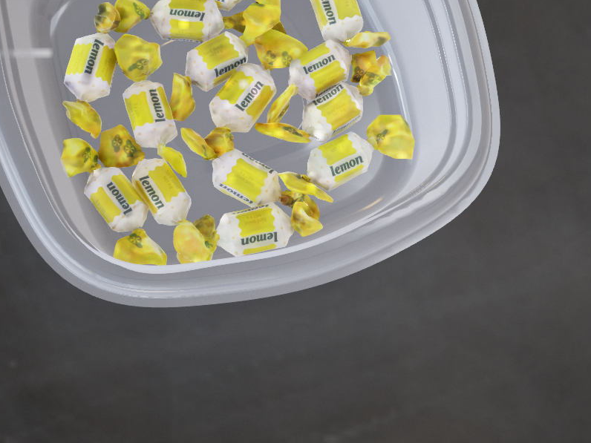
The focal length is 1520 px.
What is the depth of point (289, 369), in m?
0.542
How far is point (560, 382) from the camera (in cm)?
55.1
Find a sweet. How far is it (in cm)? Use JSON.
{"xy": [92, 81], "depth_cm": 54.8}
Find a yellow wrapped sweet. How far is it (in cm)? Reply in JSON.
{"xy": [249, 235], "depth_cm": 53.8}
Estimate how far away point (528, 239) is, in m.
0.566
